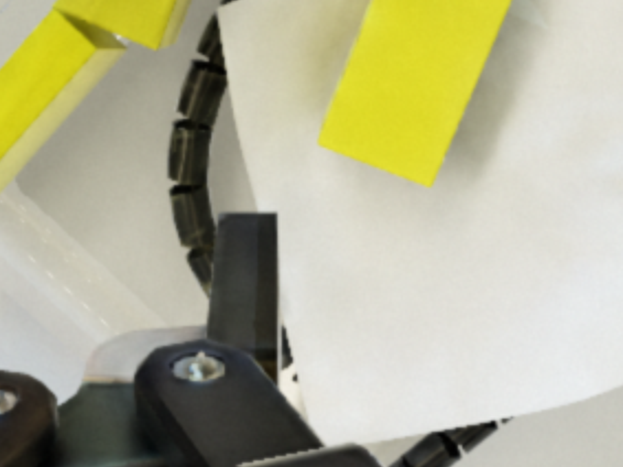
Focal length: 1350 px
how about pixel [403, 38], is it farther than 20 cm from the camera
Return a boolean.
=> True
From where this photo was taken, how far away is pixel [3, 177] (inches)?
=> 13.0 in
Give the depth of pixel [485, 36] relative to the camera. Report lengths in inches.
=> 12.3 in
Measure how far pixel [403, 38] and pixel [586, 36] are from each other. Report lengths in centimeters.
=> 5.5 cm
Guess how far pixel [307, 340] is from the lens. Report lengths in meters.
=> 0.348 m
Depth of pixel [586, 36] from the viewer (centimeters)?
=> 34.0 cm
